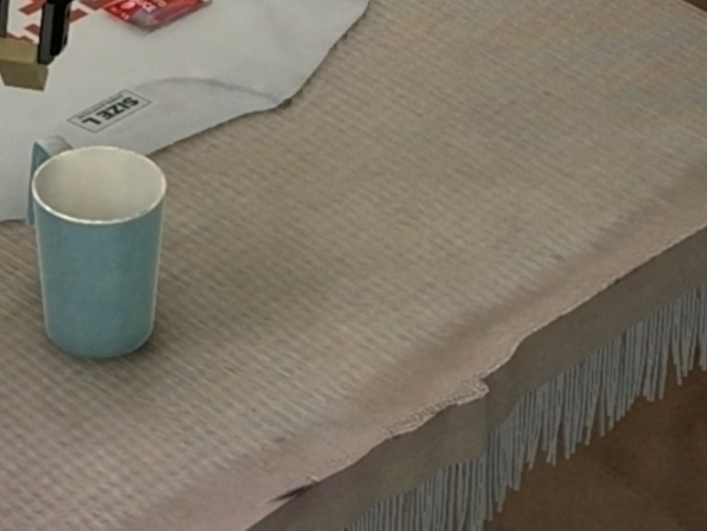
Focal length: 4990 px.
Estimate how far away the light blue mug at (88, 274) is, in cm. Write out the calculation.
Real size ≈ 12.4 cm
Edges: (81, 355), (101, 146)
Size in pixels = sqrt((101 - 81)^2 + (355 - 146)^2) = 210 px
Depth = focal length * real size / size in pixels = 4990 * 12.4 / 210 = 294.6 cm
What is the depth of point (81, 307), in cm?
293.0
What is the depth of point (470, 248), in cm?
305.5
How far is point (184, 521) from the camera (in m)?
2.825
